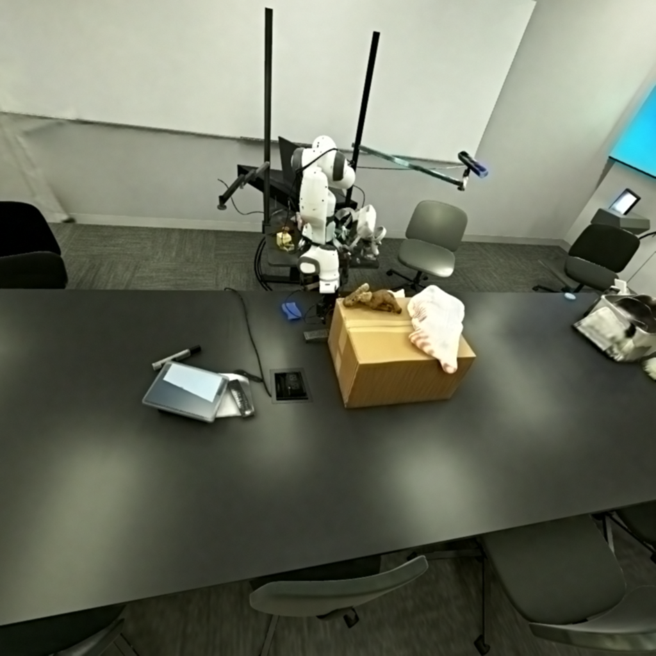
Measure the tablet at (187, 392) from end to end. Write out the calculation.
Real size: about 24.3 cm
Opposite edges: (153, 382), (221, 402)
Apparent size = sqrt((221 - 153)^2 + (402 - 382)^2) = 71 px
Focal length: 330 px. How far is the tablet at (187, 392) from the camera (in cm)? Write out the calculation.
Distance = focal length * real size / apparent size = 330 * 24.3 / 71 = 112.9 cm
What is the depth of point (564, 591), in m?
1.092
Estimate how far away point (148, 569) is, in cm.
84.3
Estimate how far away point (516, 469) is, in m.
1.203
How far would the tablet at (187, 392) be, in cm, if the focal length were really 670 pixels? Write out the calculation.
Distance = focal length * real size / apparent size = 670 * 24.3 / 71 = 229.3 cm
